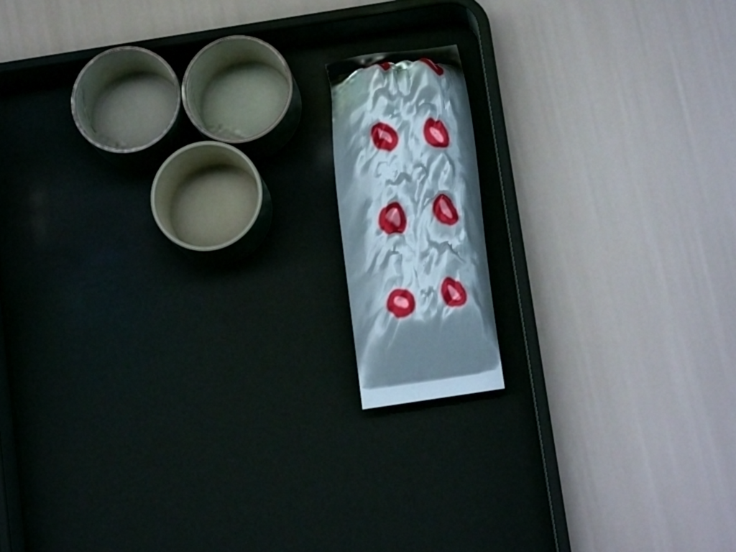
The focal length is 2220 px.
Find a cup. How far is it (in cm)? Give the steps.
Location: (136, 90)
Endpoints: (89, 142), (174, 72)
Apparent size = √((174 − 89)² + (142 − 72)²) = 110 px
Real size ≈ 5.6 cm
Distance from the camera = focal length × real size ÷ apparent size = 2220 × 5.6 ÷ 110 = 113.0 cm
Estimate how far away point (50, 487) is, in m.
1.129
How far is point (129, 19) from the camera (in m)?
1.182
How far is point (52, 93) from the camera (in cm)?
117.3
